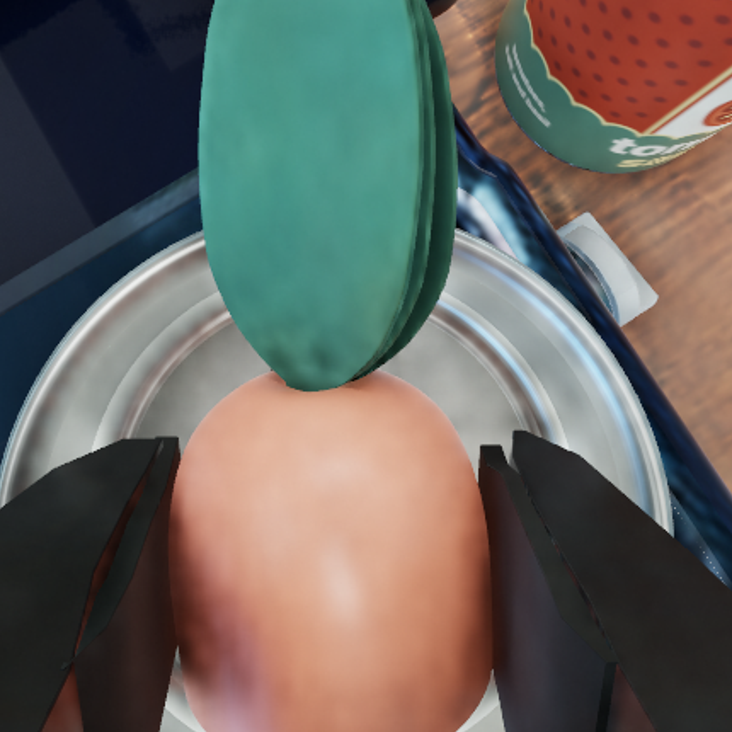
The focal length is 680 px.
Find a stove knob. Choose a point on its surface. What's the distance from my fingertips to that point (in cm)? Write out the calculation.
Where the fingertips would meet: at (331, 524), depth ≈ 9.0 cm
Stove knob: at (622, 285), depth ≈ 15.3 cm
Forward = object depth - fingertip depth = 15.3 - 9.0 = 6.3 cm
Right of the fingertips ≈ 6.5 cm
Down from the fingertips ≈ -3.4 cm
Distance = √(forward² + right² + down²) = √(6.3² + 6.5² + (-3.4)²) = 9.7 cm
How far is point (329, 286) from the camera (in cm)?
7.1
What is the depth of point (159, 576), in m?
0.07
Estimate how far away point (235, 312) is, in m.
0.08
